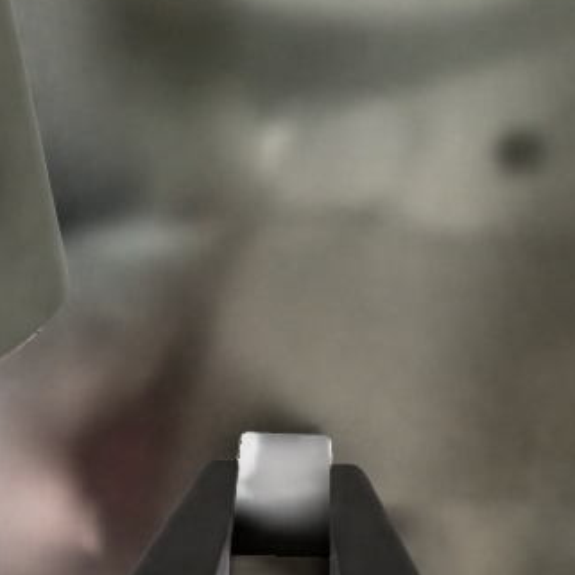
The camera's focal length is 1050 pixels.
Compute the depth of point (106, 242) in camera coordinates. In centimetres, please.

Around 10.7 centimetres.

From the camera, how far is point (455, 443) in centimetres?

Around 11.4 centimetres.

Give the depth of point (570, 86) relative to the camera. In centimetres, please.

Around 9.7 centimetres.

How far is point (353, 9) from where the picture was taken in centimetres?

Around 9.6 centimetres.

